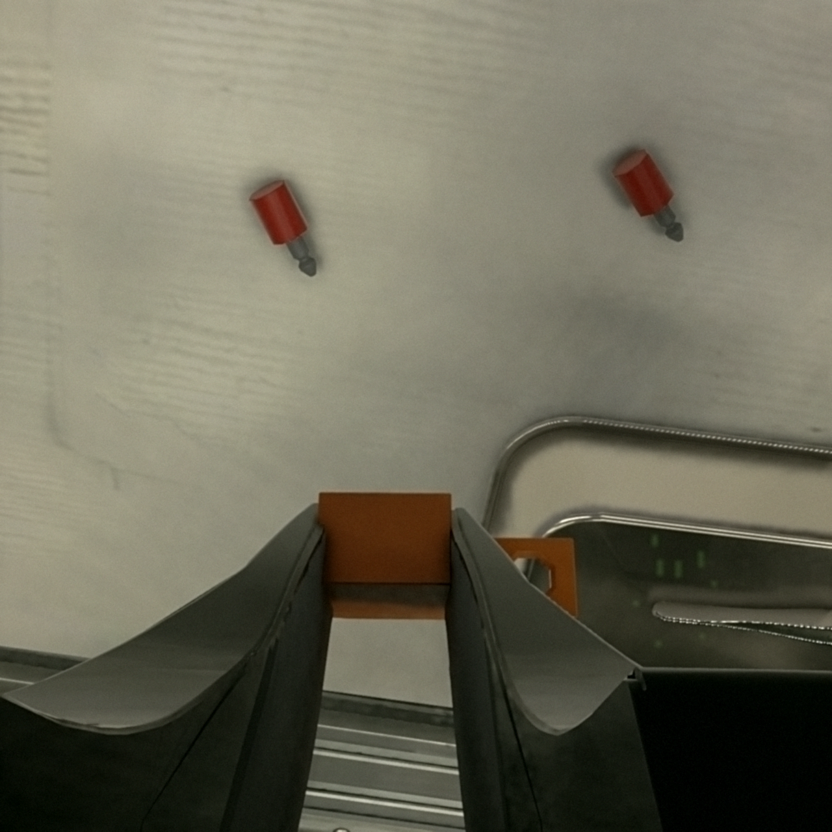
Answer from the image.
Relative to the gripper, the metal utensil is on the right.
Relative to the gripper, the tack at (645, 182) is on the right.
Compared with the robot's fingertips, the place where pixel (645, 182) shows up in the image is higher.
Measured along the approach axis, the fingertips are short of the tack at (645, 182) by 14.9 centimetres.
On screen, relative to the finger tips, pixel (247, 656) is lower.
